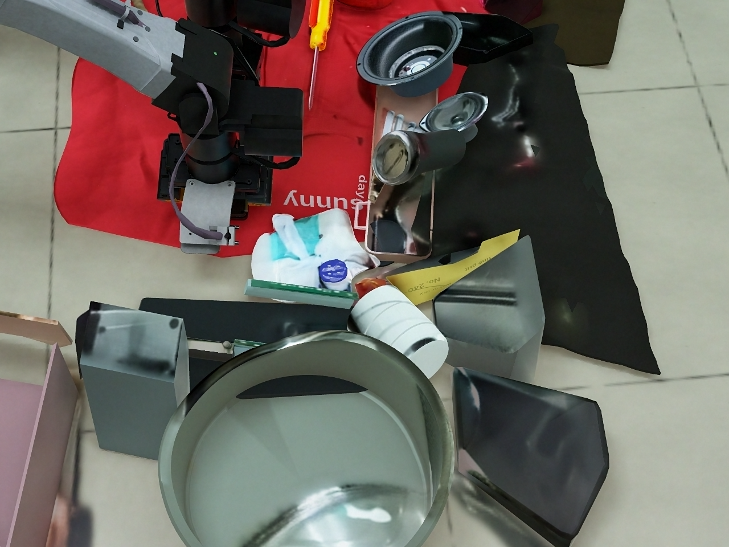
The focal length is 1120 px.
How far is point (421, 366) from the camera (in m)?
1.15
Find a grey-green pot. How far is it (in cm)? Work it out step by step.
Pixel: (317, 456)
Edge pixels: (162, 438), (453, 438)
Size in the image = 453 − 162 = 291 px
True size ≈ 27.2 cm
Distance = focal length × true size ÷ size in the image = 1120 × 27.2 ÷ 291 = 104.7 cm
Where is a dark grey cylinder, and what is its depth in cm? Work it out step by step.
Pixel: (406, 157)
Edge pixels: (372, 166), (462, 133)
Size in the image = √((462 − 372)² + (166 − 133)²) = 96 px
True size ≈ 11.1 cm
Distance = focal length × true size ÷ size in the image = 1120 × 11.1 ÷ 96 = 129.5 cm
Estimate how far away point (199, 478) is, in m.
1.13
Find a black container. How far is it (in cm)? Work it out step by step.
Pixel: (551, 433)
Edge pixels: (456, 443), (604, 480)
Size in the image = √((604 − 456)² + (480 − 443)²) = 153 px
True size ≈ 15.2 cm
Distance = focal length × true size ÷ size in the image = 1120 × 15.2 ÷ 153 = 111.3 cm
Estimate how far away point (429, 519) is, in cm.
101.5
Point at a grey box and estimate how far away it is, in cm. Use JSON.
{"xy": [127, 371], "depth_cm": 104.8}
